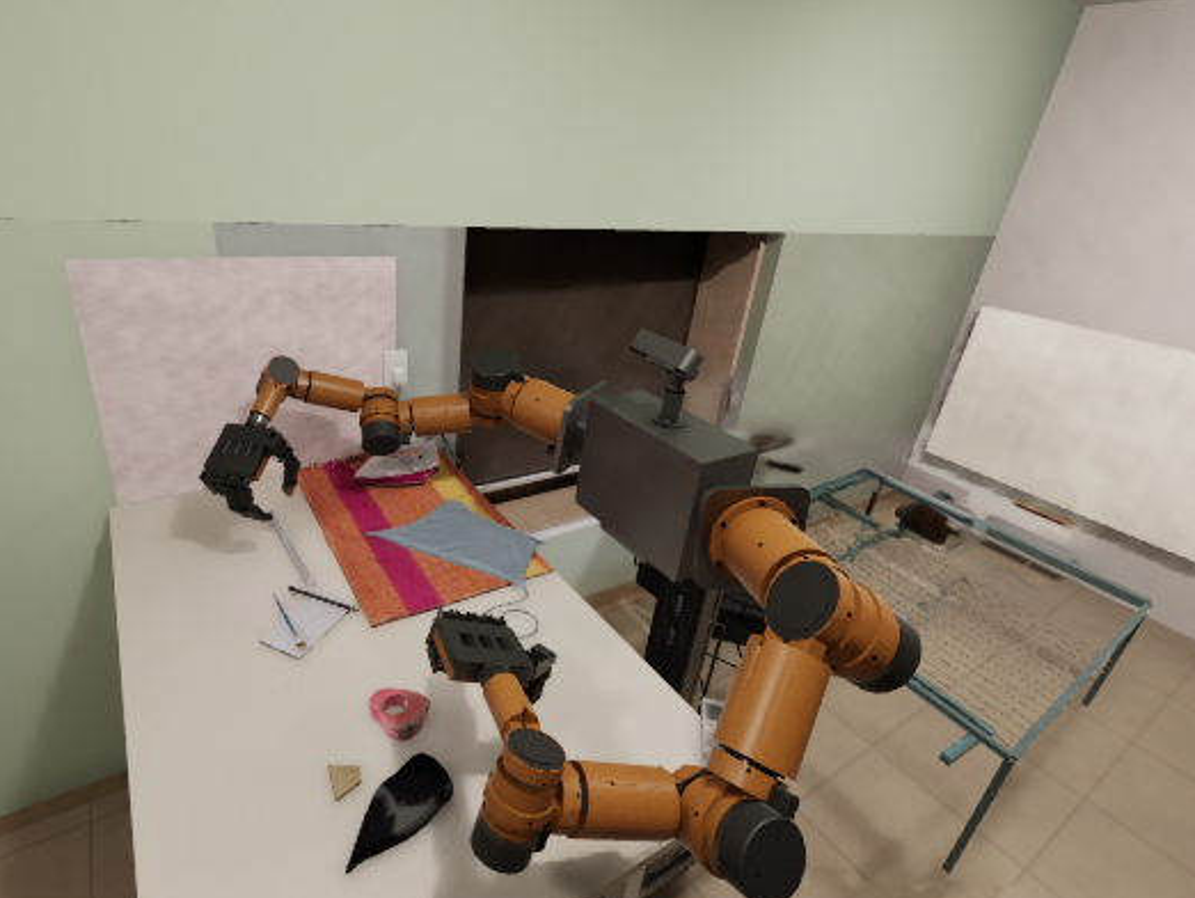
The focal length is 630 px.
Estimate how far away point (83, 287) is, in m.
1.387
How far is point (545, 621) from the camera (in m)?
1.358
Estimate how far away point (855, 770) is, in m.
2.256
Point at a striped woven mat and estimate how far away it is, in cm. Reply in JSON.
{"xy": [369, 576], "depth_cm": 142.7}
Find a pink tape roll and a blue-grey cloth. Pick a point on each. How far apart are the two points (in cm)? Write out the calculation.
Pink tape roll: pixel (392, 725), depth: about 105.2 cm
Blue-grey cloth: pixel (484, 550), depth: about 155.4 cm
Difference in the image plane: about 23.5 cm
Depth difference = 155.4 - 105.2 = 50.2 cm
Total distance = sqrt(difference in the image plane^2 + depth difference^2) = sqrt(23.5^2 + 50.2^2) = 55.4 cm
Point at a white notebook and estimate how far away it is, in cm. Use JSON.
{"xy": [310, 631], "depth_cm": 125.8}
